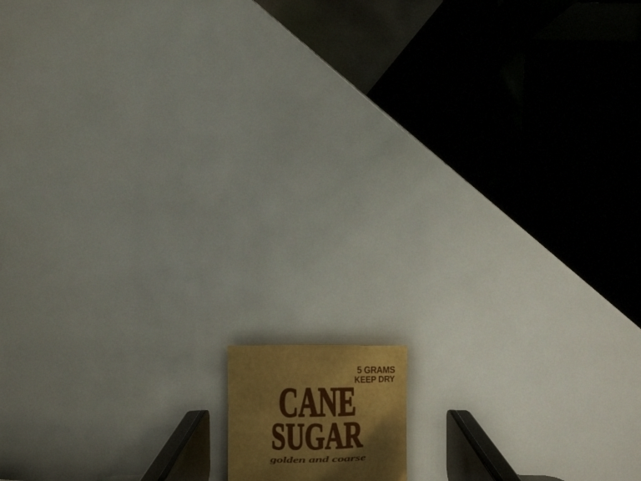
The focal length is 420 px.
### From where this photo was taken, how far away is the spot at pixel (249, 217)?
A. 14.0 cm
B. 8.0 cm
A. 14.0 cm

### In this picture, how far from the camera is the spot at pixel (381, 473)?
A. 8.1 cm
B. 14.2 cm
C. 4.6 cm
B. 14.2 cm

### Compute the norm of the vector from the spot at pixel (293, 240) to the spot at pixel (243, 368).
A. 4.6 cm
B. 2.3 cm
A. 4.6 cm

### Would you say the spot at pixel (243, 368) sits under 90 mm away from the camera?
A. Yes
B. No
B. No

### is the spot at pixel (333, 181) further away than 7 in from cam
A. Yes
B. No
B. No

